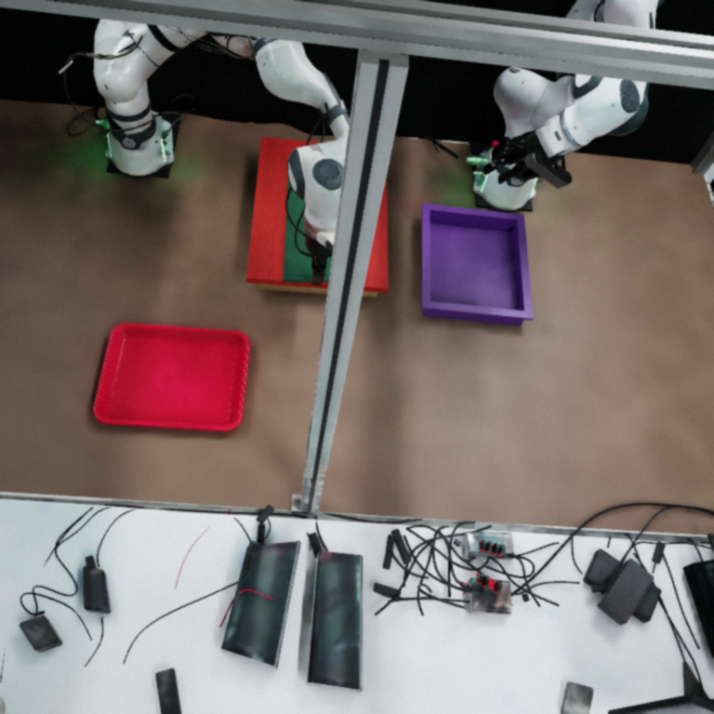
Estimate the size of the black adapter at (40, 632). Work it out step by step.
Physical span ≈ 6.8 cm
Edges: (31, 619), (50, 648)
Apparent span = sqrt((50 - 31)^2 + (648 - 619)^2) = 35 px
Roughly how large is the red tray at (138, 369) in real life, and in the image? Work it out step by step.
Physical span ≈ 33.7 cm
Edges: (101, 372), (246, 383)
Apparent span = sqrt((246 - 101)^2 + (383 - 372)^2) = 145 px
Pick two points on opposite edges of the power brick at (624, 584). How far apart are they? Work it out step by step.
Physical span ≈ 13.3 cm
Edges: (602, 611), (640, 565)
Apparent span = sqrt((640 - 602)^2 + (611 - 565)^2) = 60 px
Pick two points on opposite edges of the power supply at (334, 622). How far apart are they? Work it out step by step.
Physical span ≈ 26.1 cm
Edges: (334, 552), (334, 688)
Apparent span = 688 - 552 = 136 px
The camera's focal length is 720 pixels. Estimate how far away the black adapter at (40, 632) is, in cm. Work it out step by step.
Depth = focal length * physical span / apparent span = 720 * 6.8 / 35 = 139.9 cm
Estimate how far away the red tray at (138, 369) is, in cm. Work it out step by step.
Depth = focal length * physical span / apparent span = 720 * 33.7 / 145 = 167.3 cm
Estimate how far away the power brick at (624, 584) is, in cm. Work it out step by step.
Depth = focal length * physical span / apparent span = 720 * 13.3 / 60 = 159.6 cm
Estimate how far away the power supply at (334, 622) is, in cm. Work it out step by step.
Depth = focal length * physical span / apparent span = 720 * 26.1 / 136 = 138.2 cm
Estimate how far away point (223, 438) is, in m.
1.66
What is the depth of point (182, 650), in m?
1.44
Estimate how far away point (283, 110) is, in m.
2.15
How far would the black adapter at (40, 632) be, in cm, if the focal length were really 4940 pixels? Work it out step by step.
Depth = focal length * physical span / apparent span = 4940 * 6.8 / 35 = 959.8 cm
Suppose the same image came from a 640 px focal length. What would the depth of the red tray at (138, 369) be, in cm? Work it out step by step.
Depth = focal length * physical span / apparent span = 640 * 33.7 / 145 = 148.7 cm
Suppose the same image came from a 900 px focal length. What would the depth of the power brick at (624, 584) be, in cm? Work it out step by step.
Depth = focal length * physical span / apparent span = 900 * 13.3 / 60 = 199.5 cm
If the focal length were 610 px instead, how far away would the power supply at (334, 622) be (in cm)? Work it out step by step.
Depth = focal length * physical span / apparent span = 610 * 26.1 / 136 = 117.1 cm
